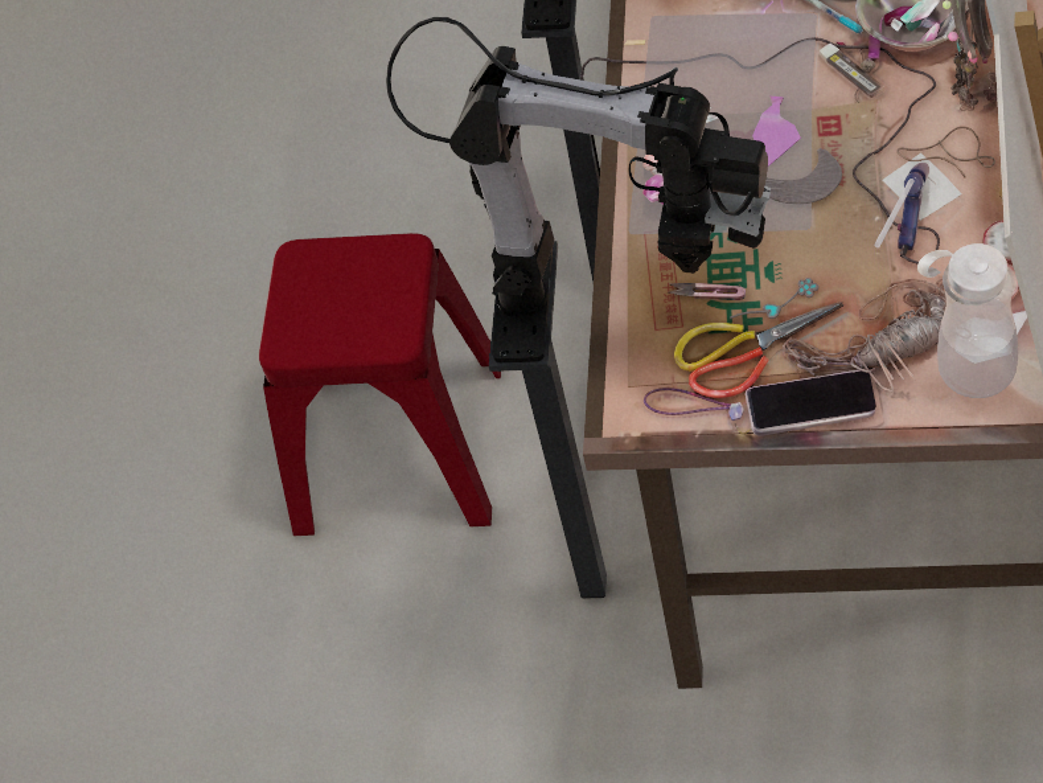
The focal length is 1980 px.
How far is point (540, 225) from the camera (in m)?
2.60
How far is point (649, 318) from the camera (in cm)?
270.7
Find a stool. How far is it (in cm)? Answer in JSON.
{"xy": [362, 310], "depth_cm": 319.4}
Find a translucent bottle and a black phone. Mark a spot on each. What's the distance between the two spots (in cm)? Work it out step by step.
Translucent bottle: at (970, 273), depth ≈ 244.3 cm
Black phone: at (829, 404), depth ≈ 259.9 cm
Gap across the image ≈ 24.5 cm
Depth gap = 259.9 - 244.3 = 15.6 cm
Straight-line distance = √(gap across the image² + depth gap²) = √(24.5² + 15.6²) = 29.0 cm
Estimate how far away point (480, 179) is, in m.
2.49
